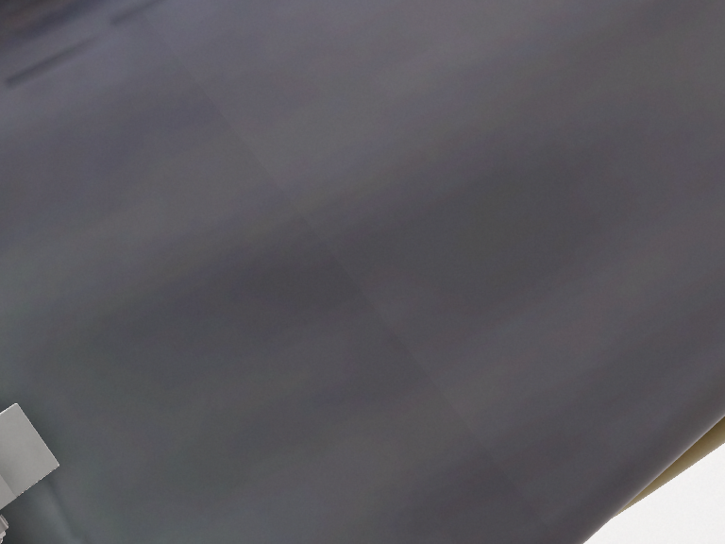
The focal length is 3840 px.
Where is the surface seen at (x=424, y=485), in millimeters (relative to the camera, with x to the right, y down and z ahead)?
(13, 44, 785)

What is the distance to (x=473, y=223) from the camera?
0.79 meters

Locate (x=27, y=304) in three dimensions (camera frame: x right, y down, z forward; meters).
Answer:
(-0.067, 0.007, 0.773)

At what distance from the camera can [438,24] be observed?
791 millimetres

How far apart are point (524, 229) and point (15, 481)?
122mm

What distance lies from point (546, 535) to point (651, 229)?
2.65 inches

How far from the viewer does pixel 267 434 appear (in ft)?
2.56

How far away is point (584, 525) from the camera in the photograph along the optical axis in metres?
0.79

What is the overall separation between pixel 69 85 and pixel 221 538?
0.10 m

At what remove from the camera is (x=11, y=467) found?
2.437ft

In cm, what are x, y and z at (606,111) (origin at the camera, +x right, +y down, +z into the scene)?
(5.1, -3.3, 79.7)

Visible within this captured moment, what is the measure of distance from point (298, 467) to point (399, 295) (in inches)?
1.61

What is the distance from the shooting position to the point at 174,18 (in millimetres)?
780

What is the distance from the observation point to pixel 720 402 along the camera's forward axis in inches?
31.51

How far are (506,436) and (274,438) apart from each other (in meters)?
0.05

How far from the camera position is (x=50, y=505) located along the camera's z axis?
0.77 metres

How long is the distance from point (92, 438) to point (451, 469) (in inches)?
2.91

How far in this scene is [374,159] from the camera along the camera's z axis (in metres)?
0.79
